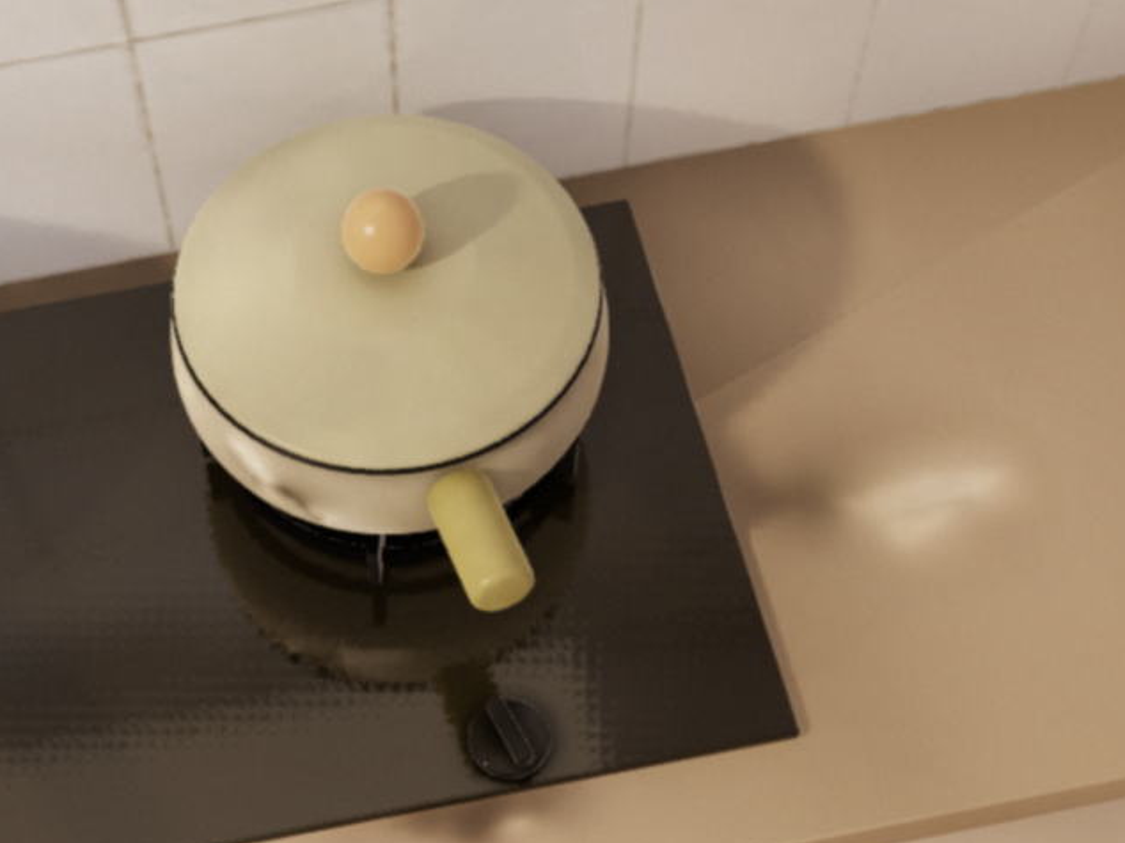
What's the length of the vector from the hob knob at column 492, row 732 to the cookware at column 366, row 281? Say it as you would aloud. Ten inches
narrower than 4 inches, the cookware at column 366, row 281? No
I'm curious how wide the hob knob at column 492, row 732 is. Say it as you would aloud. Two inches
